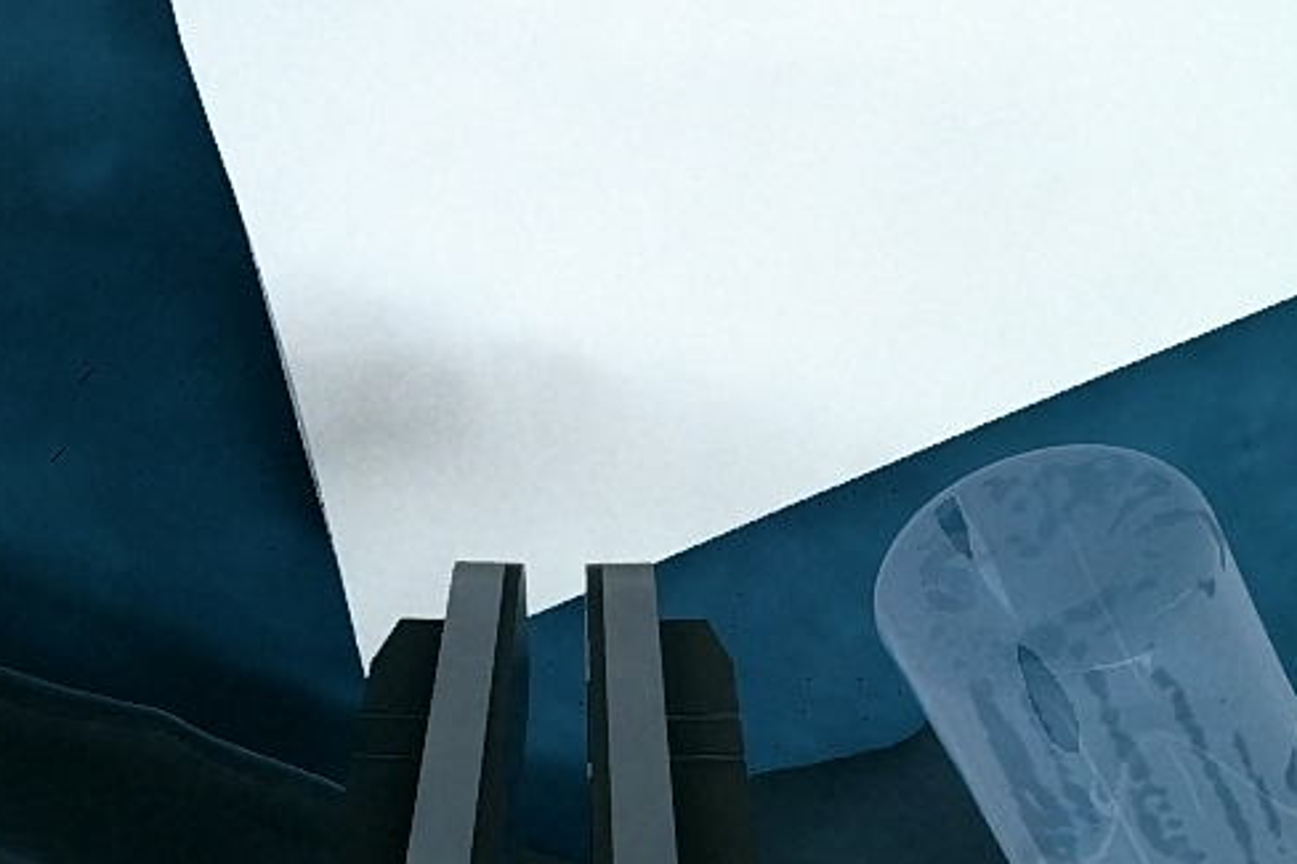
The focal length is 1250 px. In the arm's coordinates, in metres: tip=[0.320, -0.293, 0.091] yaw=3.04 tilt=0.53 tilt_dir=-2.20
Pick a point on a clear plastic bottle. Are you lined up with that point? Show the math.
Clear plastic bottle: at (1136, 687)
Where the gripper would land: (467, 505)
Error right in the image ≈ 0.091 m
Error up in the image ≈ -0.028 m
Image right, in the arm's axes = (cos(yaw), sin(yaw)) = (cos(3.04), sin(3.04)) = (-0.995, 0.101)
Image up, in the arm's axes = (-sin(yaw), cos(yaw)) = (-0.101, -0.995)
Move = error right × image right + error up × image up = 0.091 × (-0.995, 0.101) + (-0.028) × (-0.101, -0.995) = (-0.088, 0.037) m
Target = tip + move = (0.320, -0.293) + (-0.088, 0.037) = (0.232, -0.256) m
Distance to move = √((-0.088)² + 0.037²) = 0.095 m
Lined up (within 0.02 m)? 0.095 ≥ 0.02, so no
